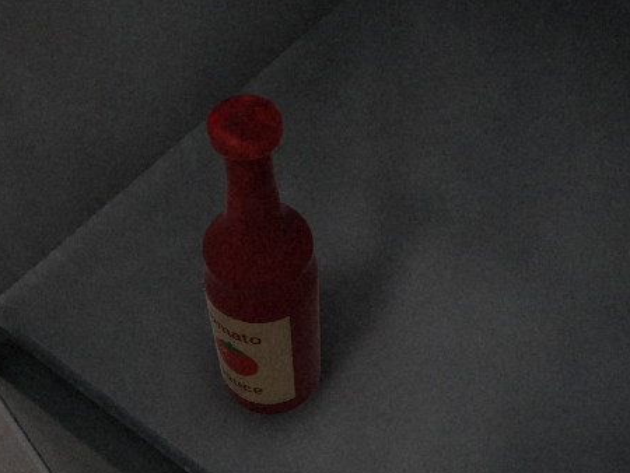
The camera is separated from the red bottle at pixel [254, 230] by 19.4 centimeters.
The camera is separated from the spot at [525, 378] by 26.0 centimeters.
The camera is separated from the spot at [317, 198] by 30.8 centimeters.
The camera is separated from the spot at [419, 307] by 27.7 centimeters.
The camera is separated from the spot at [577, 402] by 25.4 centimeters.
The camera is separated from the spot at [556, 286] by 28.1 centimeters.
